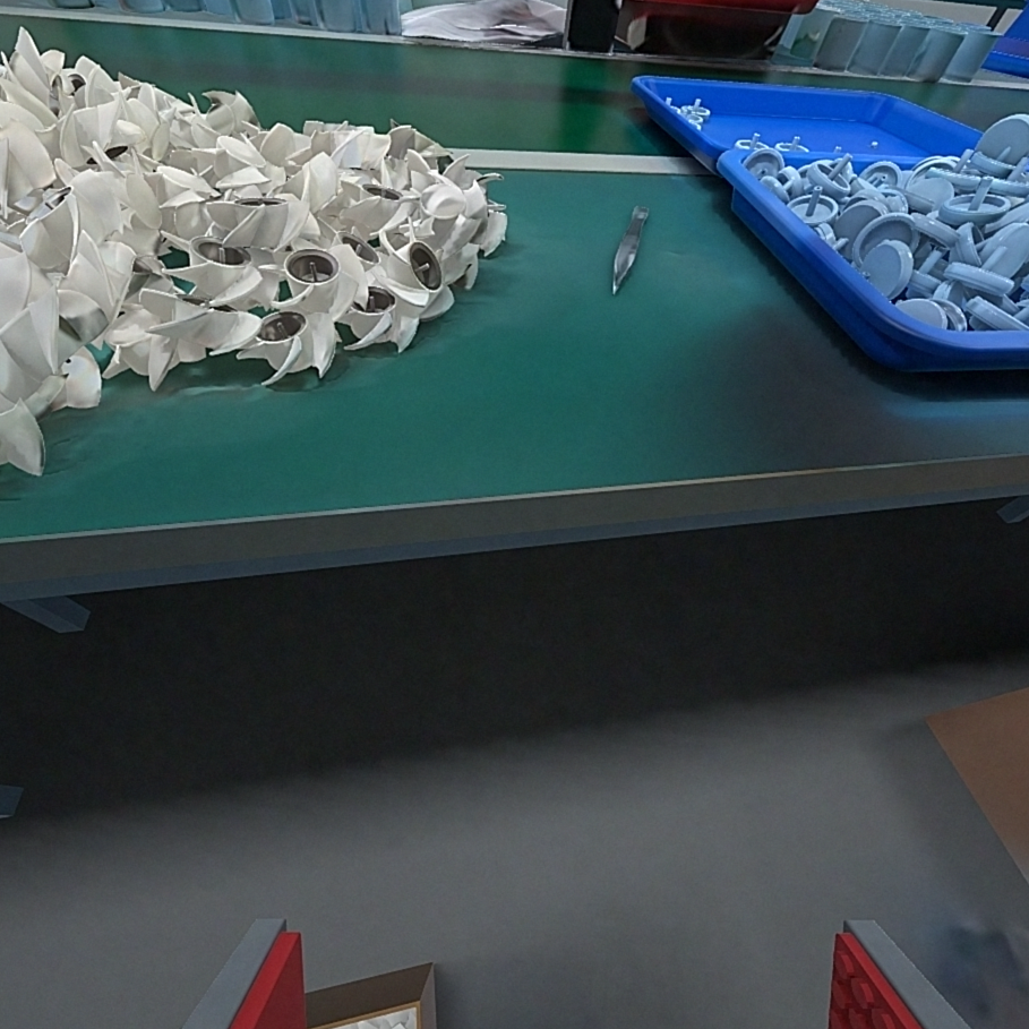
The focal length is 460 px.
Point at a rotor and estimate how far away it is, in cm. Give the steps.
Position in the image: (446, 207)
Edges: (426, 169), (463, 246)
Apparent size = √((463 − 426)² + (246 − 169)²) = 85 px
True size ≈ 4.7 cm
Distance from the camera = focal length × true size ÷ apparent size = 460 × 4.7 ÷ 85 = 25.4 cm
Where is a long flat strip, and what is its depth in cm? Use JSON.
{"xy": [634, 162], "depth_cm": 41.3}
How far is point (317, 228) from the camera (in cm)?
22.5
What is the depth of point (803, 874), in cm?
73.3
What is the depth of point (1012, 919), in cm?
72.1
